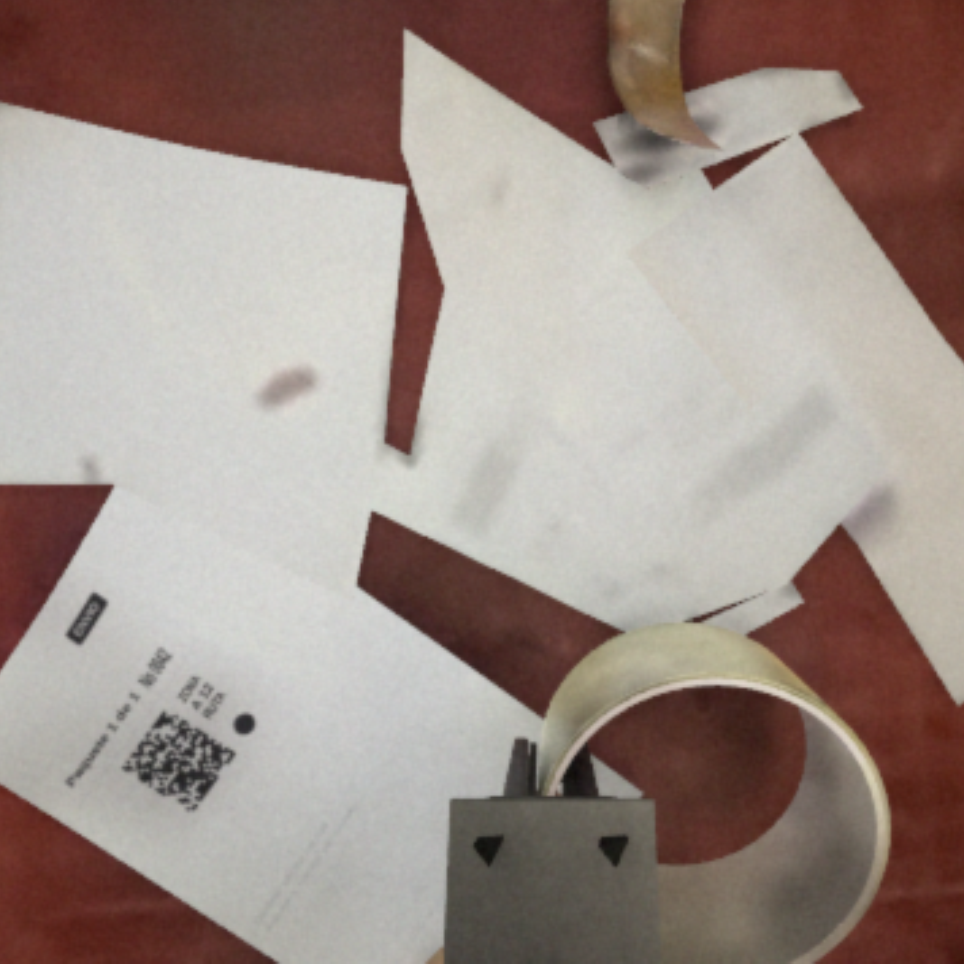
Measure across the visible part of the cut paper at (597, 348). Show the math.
Real size ~ 14.4 cm
Edge pixels: (492, 568), (681, 176)
Apparent size = sqrt((681 - 492)**2 + (568 - 176)**2) = 435 px
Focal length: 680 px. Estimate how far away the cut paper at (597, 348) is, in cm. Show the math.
Depth = focal length * real size / apparent size = 680 * 14.4 / 435 = 22.5 cm
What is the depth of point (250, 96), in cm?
22.2
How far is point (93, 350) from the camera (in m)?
0.228
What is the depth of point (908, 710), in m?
0.241
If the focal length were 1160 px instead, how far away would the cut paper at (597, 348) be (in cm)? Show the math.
Depth = focal length * real size / apparent size = 1160 * 14.4 / 435 = 38.4 cm
